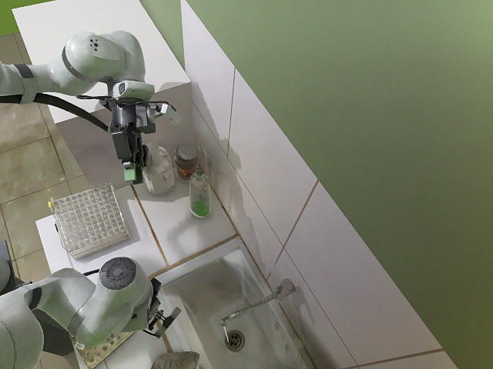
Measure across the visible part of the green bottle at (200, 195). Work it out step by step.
Actual span ≈ 6.7 cm
Edge pixels: (189, 195), (210, 195)
Span in pixels = 210 - 189 = 21 px
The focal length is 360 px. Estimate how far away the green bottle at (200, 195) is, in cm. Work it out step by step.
Depth = focal length · actual span / span in pixels = 360 · 6.7 / 21 = 114.9 cm
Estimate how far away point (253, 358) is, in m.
1.25
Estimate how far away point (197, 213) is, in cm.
119.6
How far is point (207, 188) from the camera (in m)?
1.09
